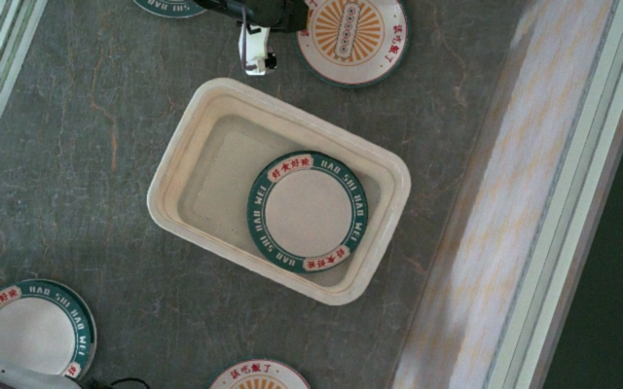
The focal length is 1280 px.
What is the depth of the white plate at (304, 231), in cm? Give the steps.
Actual span ≈ 18.0 cm
Edge pixels: (279, 160), (333, 267)
Apparent span = √((333 − 279)² + (267 − 160)²) = 120 px
Depth = focal length × actual span ÷ apparent span = 1280 × 18.0 ÷ 120 = 192.0 cm
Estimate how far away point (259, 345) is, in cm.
194.6
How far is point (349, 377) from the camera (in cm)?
194.5
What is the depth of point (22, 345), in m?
1.92
